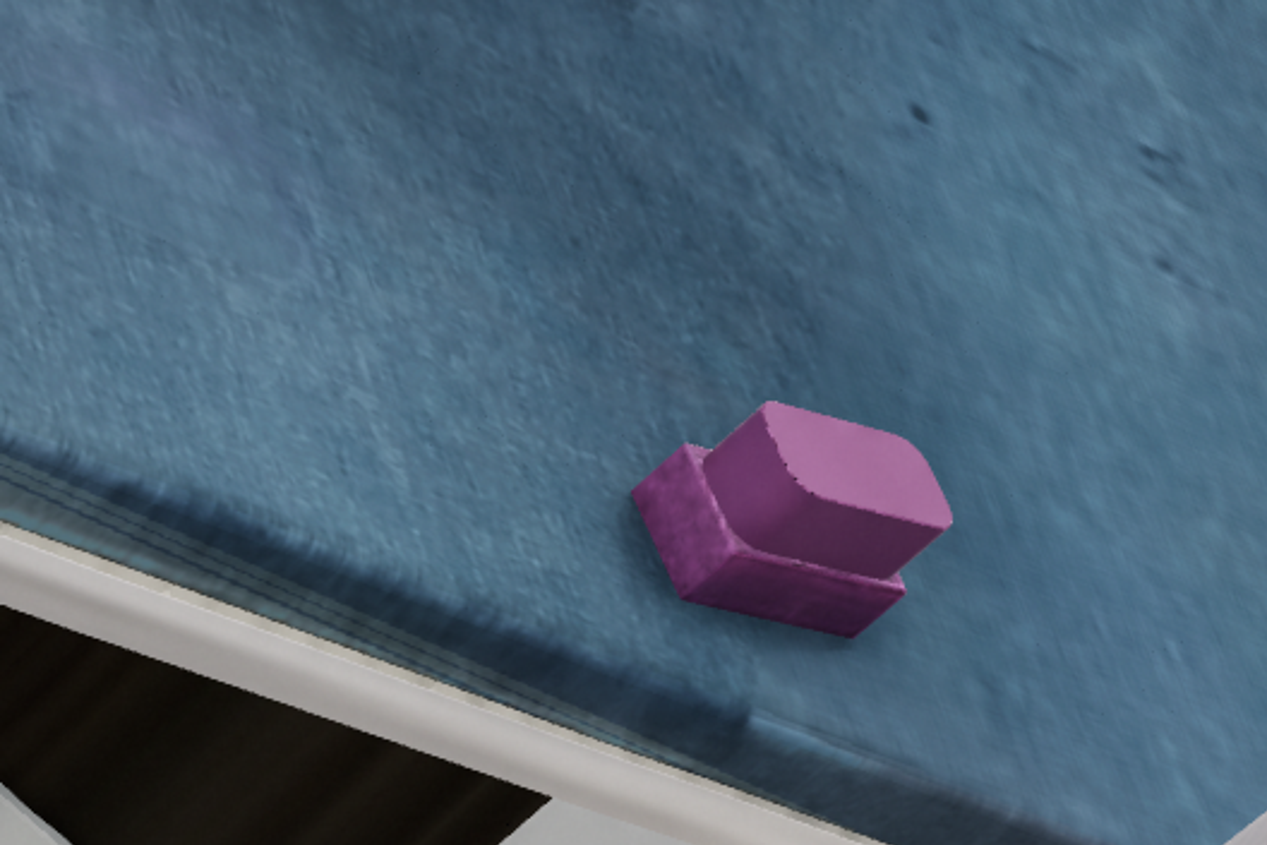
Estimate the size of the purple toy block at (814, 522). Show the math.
Real span ≈ 6.6 cm
Opposite edges: (645, 480), (923, 549)
Apparent span = √((923 − 645)² + (549 − 480)²) = 286 px
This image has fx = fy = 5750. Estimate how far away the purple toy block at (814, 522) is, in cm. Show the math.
Distance from the camera = focal length × real span ÷ apparent span = 5750 × 6.6 ÷ 286 = 132.7 cm
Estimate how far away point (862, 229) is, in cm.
145.3
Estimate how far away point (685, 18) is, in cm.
145.3
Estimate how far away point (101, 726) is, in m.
2.191
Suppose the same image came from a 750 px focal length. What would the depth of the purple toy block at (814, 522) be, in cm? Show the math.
Distance from the camera = focal length × real span ÷ apparent span = 750 × 6.6 ÷ 286 = 17.3 cm
